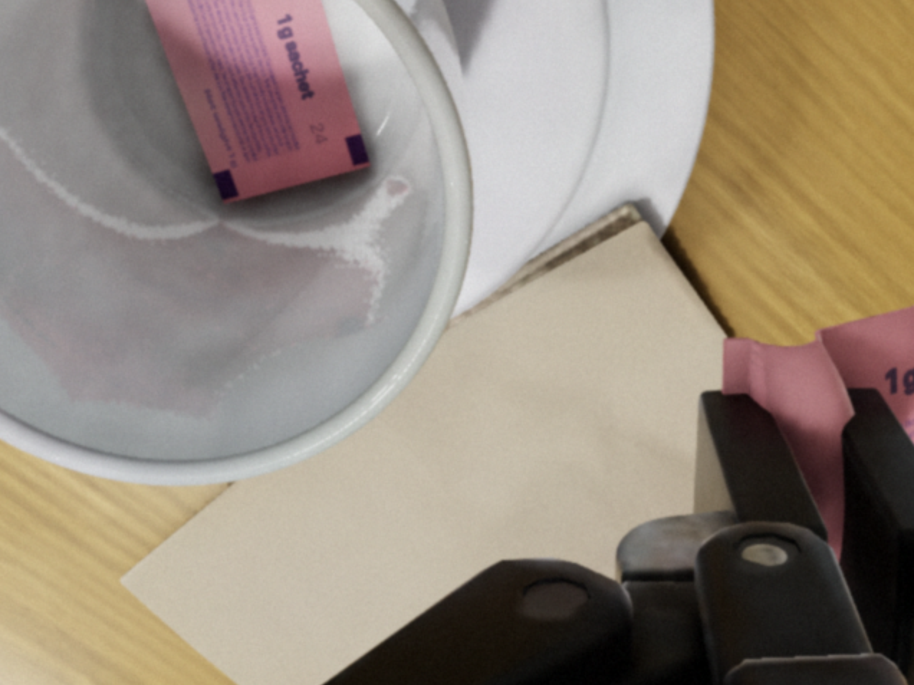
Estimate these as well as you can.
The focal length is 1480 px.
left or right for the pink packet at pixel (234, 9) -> left
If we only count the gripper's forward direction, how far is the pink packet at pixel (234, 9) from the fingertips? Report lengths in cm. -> 16.7
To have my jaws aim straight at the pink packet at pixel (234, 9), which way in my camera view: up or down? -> up
